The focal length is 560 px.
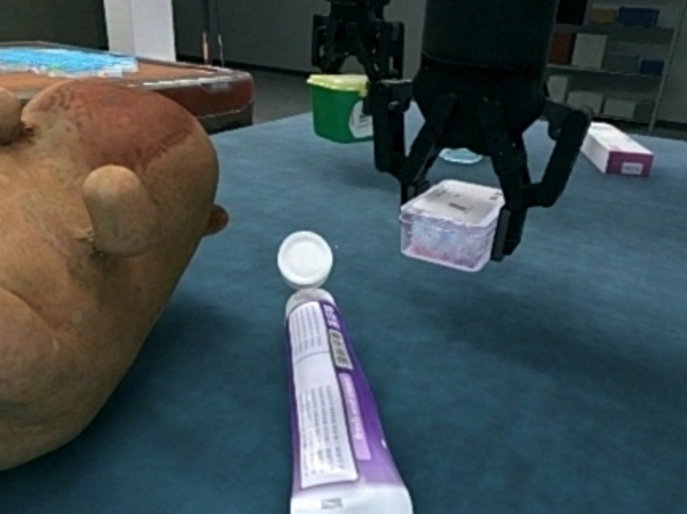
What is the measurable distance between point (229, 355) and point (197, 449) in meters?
0.075

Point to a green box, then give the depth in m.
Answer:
(337, 117), 0.612 m

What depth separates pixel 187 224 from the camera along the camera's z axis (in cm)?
30.1

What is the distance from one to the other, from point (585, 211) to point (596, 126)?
36.2cm

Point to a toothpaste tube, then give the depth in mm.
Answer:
(347, 470), 230 mm

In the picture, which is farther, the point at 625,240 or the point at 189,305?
the point at 625,240

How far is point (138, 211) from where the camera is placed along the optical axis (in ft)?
0.784

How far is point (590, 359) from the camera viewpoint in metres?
0.342

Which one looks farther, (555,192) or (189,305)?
(189,305)

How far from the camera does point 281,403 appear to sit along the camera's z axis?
11.64 inches

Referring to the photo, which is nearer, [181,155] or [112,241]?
[112,241]

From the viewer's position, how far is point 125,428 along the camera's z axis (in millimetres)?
275

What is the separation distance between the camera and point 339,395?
260 mm

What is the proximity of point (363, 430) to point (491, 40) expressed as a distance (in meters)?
0.206

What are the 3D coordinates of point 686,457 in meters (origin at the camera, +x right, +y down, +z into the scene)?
(0.169, 0.099, 0.269)

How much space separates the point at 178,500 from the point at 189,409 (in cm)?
5.7

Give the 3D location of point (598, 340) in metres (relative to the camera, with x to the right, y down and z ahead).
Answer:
(0.169, 0.055, 0.362)

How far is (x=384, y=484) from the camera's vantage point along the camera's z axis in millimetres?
229

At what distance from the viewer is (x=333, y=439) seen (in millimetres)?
239
